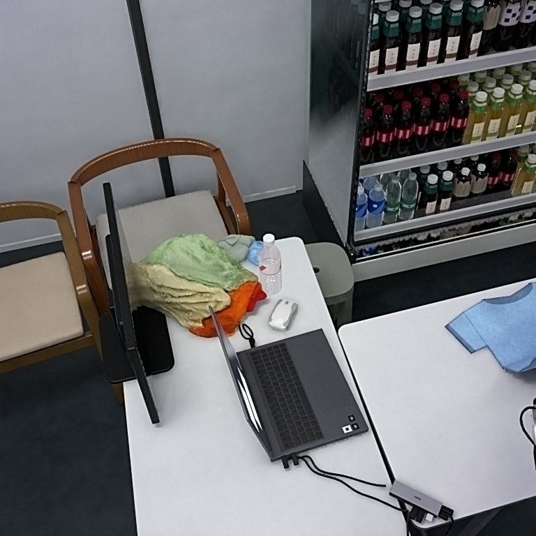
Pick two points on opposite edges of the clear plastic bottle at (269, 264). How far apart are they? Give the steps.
True span ≈ 6.3 cm
Endpoints: (258, 265), (281, 263)
Span in the image = sqrt((281 - 258)^2 + (265 - 263)^2) = 23 px
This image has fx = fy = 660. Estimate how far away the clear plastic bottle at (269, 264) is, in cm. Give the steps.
Distance from the camera = focal length * true span / span in the image = 660 * 6.3 / 23 = 180.8 cm
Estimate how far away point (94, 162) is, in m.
2.460
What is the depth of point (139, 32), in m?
2.509
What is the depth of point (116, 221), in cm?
167.7
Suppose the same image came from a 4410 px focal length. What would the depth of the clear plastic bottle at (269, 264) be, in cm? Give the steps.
Distance from the camera = focal length * true span / span in the image = 4410 * 6.3 / 23 = 1208.0 cm
